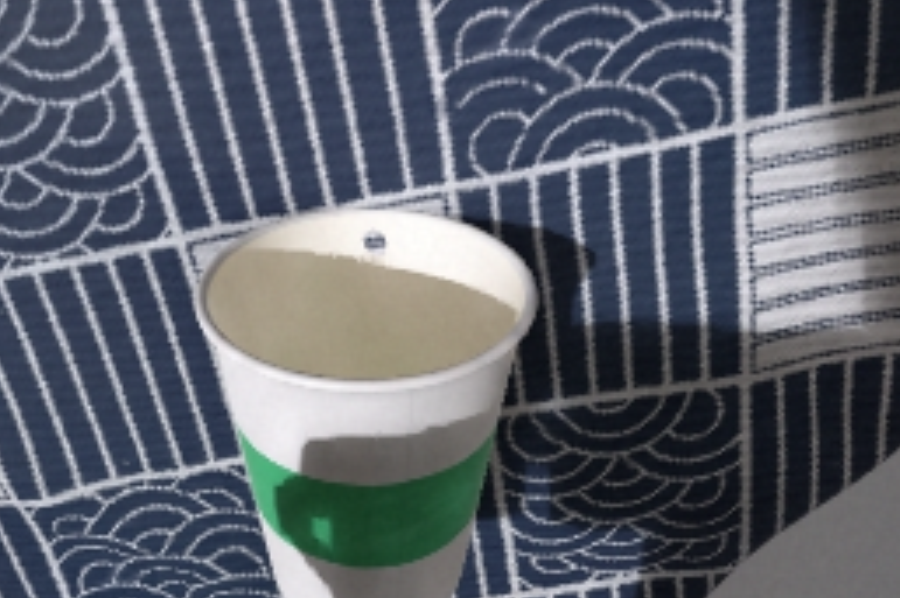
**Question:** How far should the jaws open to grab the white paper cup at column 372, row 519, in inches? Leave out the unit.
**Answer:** 2.4

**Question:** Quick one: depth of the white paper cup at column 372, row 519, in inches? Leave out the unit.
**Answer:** 6.5

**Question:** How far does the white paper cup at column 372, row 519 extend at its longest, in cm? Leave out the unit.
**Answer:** 10.5

